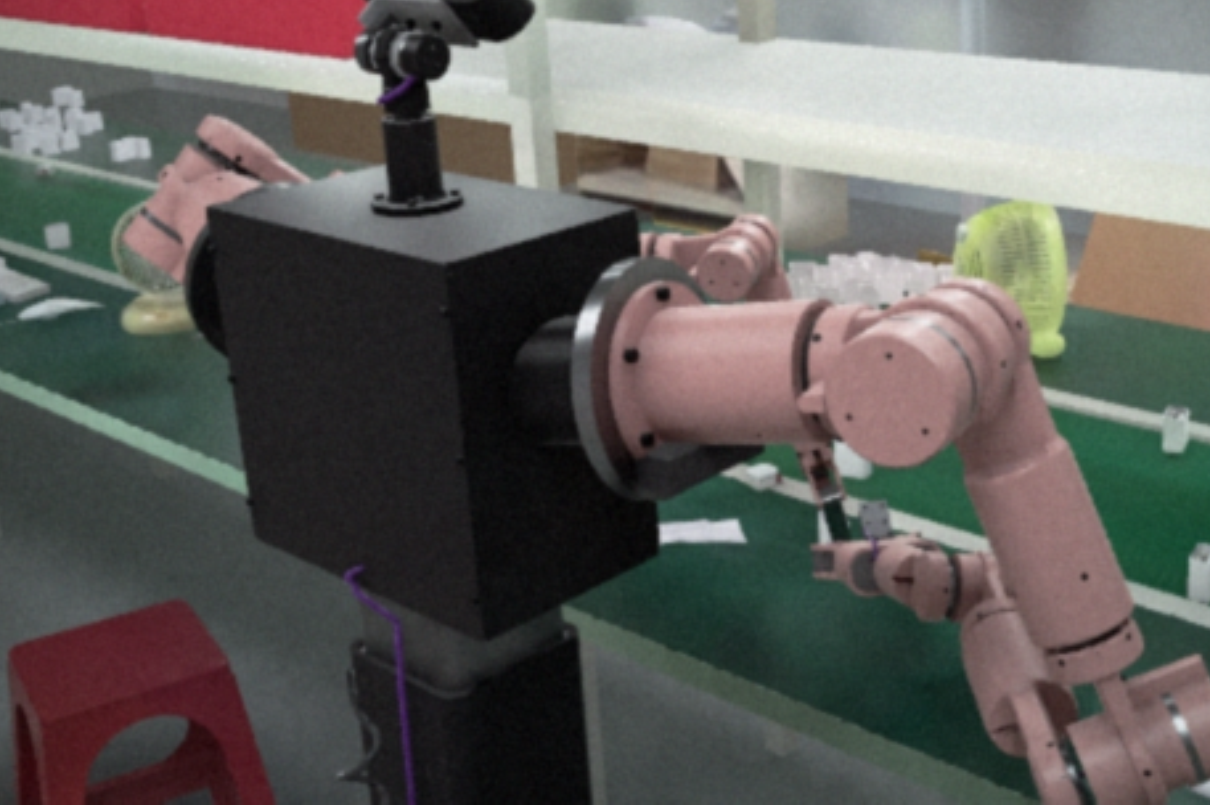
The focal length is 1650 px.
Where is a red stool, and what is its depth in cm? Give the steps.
Pixel: (78, 665)
Edge pixels: (11, 701), (243, 701)
Size in pixels = 243 - 11 = 232 px
Actual size ≈ 32.7 cm
Depth = focal length × actual size / size in pixels = 1650 × 32.7 / 232 = 232.6 cm
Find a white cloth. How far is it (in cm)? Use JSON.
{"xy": [689, 530], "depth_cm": 187.8}
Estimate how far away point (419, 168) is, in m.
1.200
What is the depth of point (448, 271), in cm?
107.6
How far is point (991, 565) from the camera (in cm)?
131.6
